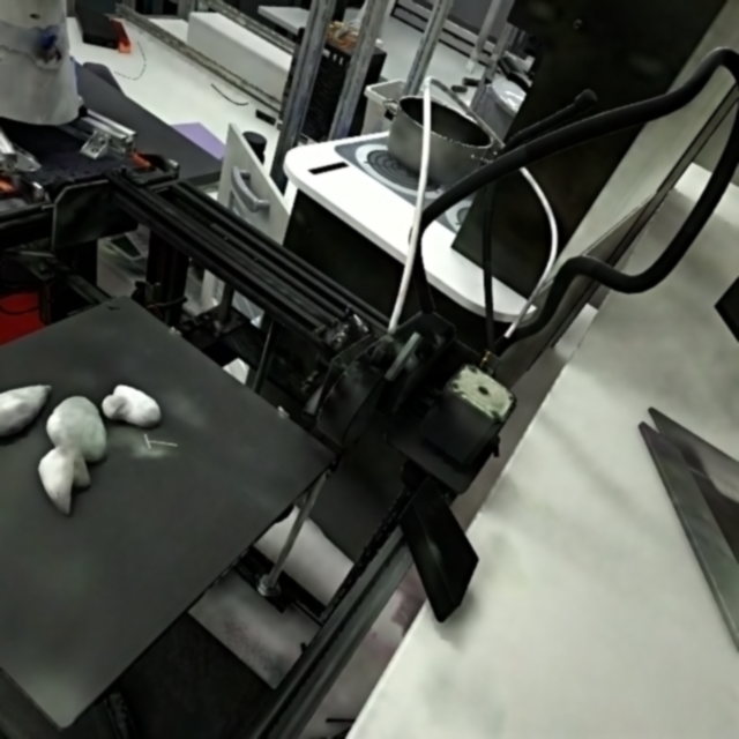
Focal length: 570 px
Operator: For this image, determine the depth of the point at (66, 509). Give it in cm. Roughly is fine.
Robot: 34
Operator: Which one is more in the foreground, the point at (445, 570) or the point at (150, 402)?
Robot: point at (445, 570)
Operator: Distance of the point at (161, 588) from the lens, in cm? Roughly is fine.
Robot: 33
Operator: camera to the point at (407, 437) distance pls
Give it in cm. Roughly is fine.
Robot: 39
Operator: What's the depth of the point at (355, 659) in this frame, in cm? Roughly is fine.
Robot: 77
